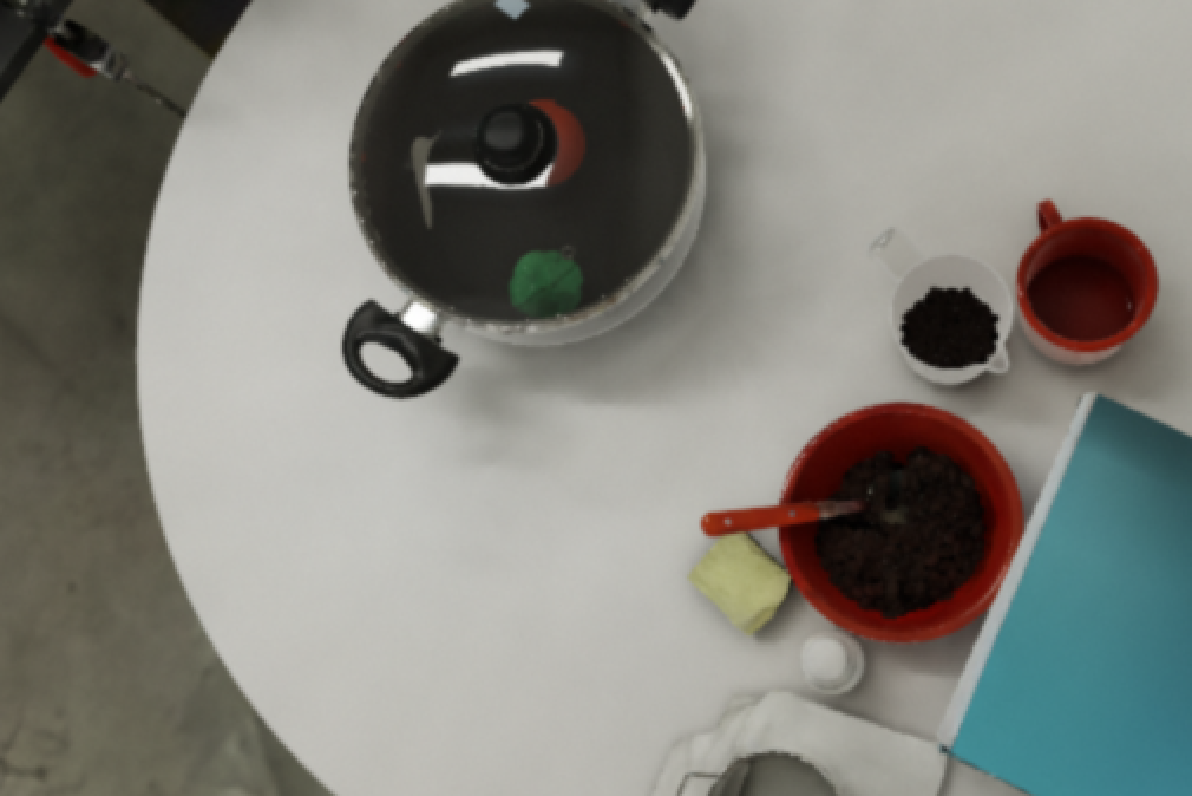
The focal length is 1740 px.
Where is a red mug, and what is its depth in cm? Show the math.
Location: (1096, 291)
Opposite edges: (1058, 360), (1108, 220)
Size in pixels = √((1108 − 1058)² + (360 − 220)²) = 149 px
Physical size ≈ 10.5 cm
Depth = focal length × physical size / size in pixels = 1740 × 10.5 / 149 = 122.6 cm
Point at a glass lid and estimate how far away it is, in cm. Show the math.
Location: (461, 152)
Opposite edges: (398, 285), (653, 31)
Size in pixels = √((653 − 398)² + (285 − 31)²) = 360 px
Physical size ≈ 24.6 cm
Depth = focal length × physical size / size in pixels = 1740 × 24.6 / 360 = 118.9 cm
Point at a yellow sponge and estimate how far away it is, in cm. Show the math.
Location: (744, 589)
Opposite edges: (710, 550), (776, 611)
Size in pixels = √((776 − 710)² + (611 − 550)²) = 90 px
Physical size ≈ 6.3 cm
Depth = focal length × physical size / size in pixels = 1740 × 6.3 / 90 = 121.8 cm
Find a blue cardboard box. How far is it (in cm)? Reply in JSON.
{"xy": [1155, 622], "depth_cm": 101.6}
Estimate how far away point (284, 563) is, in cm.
131.3
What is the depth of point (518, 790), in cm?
125.5
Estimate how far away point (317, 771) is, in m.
1.284
